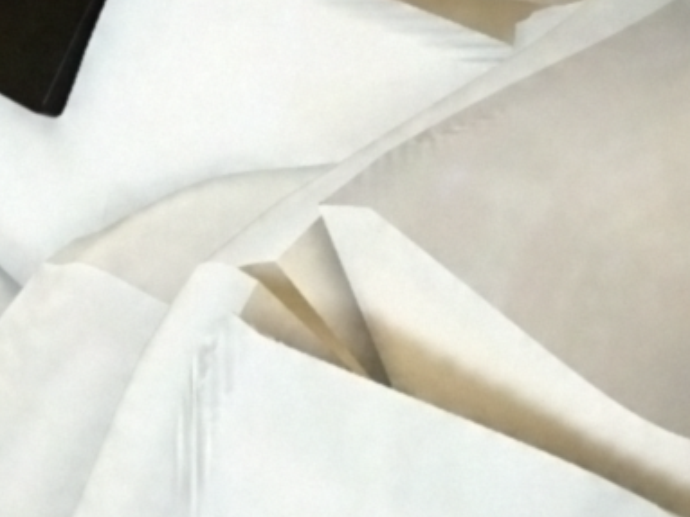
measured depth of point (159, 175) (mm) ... 288
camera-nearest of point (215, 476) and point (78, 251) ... point (215, 476)
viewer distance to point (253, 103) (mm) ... 281
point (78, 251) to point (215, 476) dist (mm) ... 79
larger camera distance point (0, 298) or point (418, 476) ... point (0, 298)
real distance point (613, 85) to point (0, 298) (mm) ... 99
